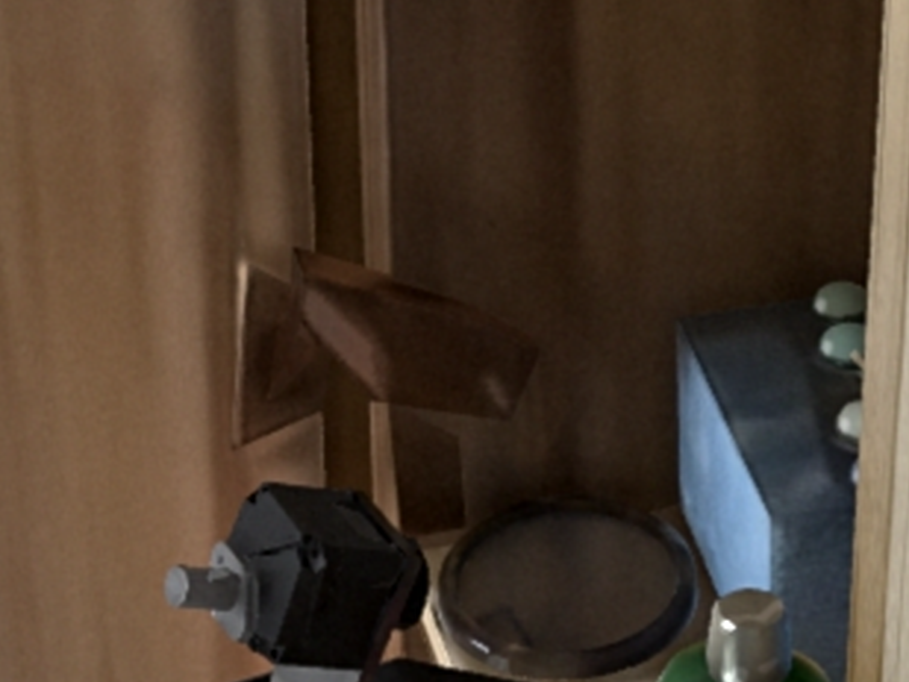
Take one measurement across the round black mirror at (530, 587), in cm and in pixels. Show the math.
Actual size ≈ 7.0 cm
Endpoints: (439, 587), (697, 587)
Size in pixels = 697 − 439 = 258 px
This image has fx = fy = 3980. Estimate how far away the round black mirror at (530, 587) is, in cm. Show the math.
Depth = focal length × actual size / size in pixels = 3980 × 7.0 / 258 = 108.0 cm
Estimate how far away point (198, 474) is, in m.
1.077
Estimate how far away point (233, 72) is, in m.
1.001
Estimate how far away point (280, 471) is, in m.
1.082
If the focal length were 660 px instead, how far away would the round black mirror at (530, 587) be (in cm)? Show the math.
Depth = focal length × actual size / size in pixels = 660 × 7.0 / 258 = 17.9 cm
